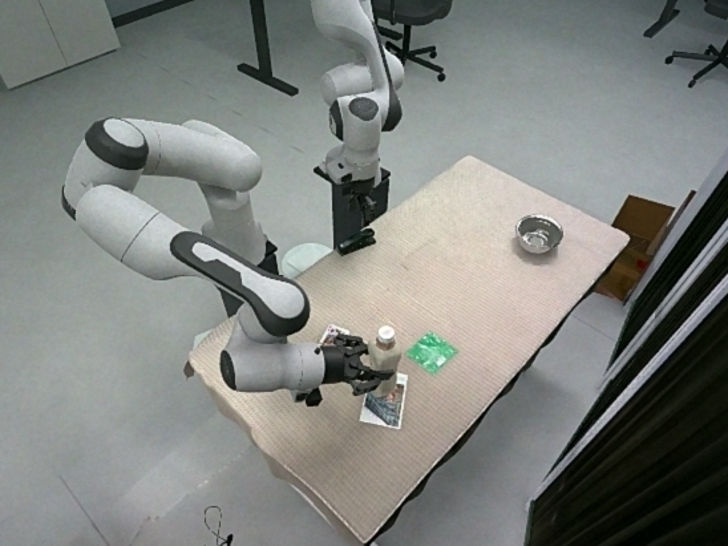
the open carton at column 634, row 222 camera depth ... 8 ft
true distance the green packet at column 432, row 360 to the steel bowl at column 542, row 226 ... 2 ft
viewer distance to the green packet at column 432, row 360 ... 4 ft
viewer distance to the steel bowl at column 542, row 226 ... 5 ft
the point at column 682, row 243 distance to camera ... 6 ft
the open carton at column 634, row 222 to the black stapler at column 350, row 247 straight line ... 6 ft
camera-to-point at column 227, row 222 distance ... 4 ft
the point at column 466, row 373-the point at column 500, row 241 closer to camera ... the point at column 466, row 373
